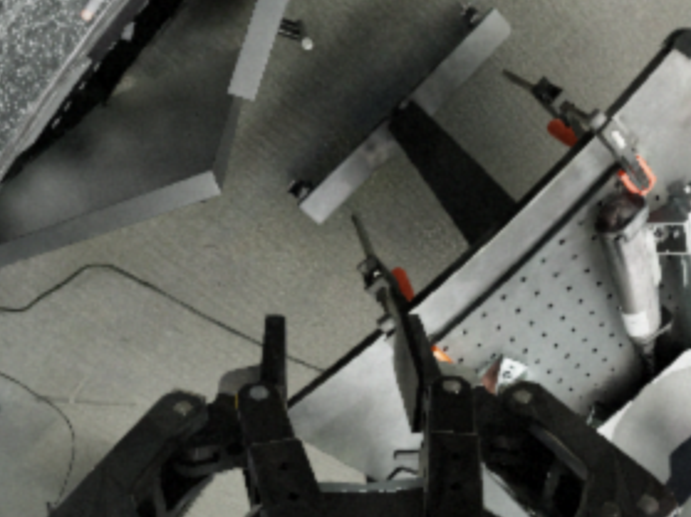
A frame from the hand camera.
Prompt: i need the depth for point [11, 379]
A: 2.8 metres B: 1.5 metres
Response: B

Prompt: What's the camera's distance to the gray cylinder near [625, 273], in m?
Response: 0.5 metres

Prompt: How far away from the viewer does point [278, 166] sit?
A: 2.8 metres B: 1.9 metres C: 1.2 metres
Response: C

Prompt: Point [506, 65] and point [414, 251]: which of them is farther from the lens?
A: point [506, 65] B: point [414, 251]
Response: B

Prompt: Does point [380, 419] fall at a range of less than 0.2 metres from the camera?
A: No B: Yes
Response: A

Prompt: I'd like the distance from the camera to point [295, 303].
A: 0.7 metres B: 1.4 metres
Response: B

